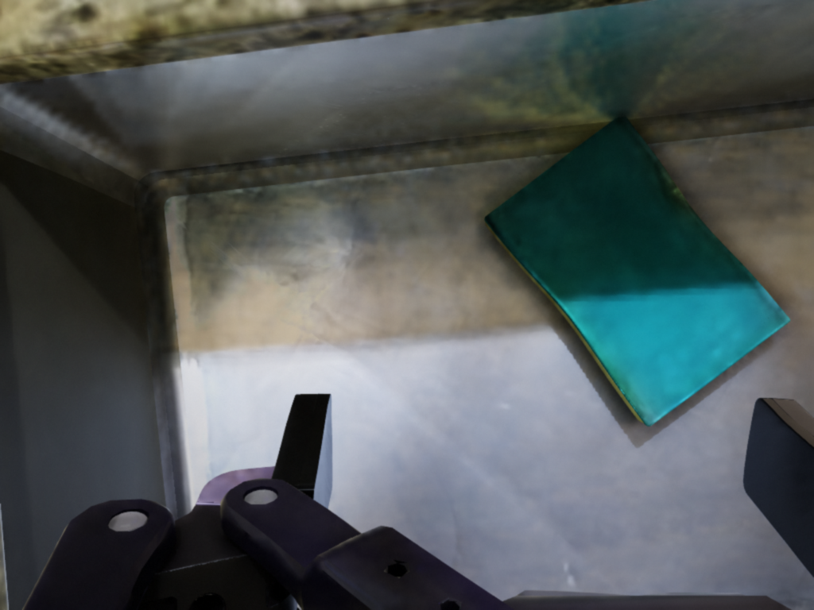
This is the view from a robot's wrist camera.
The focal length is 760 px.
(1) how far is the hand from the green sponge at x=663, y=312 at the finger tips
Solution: Something like 0.17 metres.
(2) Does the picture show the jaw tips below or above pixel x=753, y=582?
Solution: The jaw tips appear above pixel x=753, y=582 in the picture.
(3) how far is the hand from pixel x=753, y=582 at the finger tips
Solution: Something like 0.23 metres.
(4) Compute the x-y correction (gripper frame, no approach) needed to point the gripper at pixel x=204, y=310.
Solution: It's 0.12 metres left and 0.03 metres down.
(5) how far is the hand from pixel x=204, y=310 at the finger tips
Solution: Something like 0.22 metres.
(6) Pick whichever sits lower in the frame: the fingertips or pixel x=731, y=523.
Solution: Pixel x=731, y=523 is lower in the frame.
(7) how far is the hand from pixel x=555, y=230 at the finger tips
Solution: Something like 0.17 metres.
